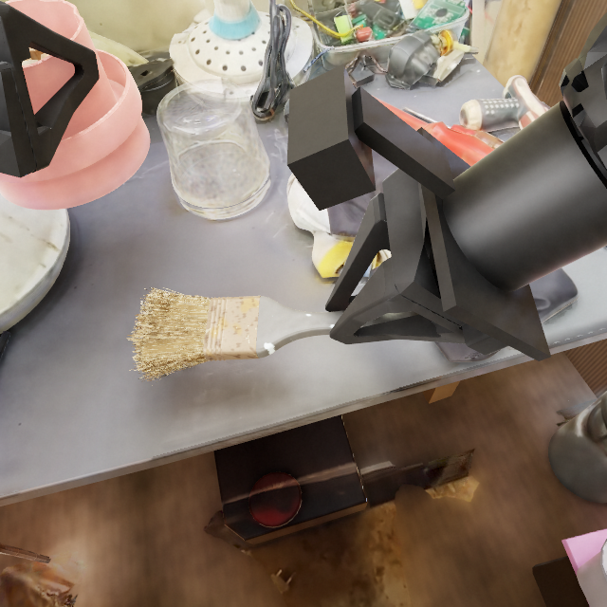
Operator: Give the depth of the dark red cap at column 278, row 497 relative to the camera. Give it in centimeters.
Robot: 66.0 cm.
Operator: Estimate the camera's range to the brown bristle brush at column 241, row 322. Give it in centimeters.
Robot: 28.3 cm.
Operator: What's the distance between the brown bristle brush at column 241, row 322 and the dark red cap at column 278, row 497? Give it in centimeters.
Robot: 45.6 cm.
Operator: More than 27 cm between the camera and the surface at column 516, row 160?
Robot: No.
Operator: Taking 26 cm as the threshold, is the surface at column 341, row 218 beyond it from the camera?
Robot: Yes.
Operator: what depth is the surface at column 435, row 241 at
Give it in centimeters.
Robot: 19.3 cm.
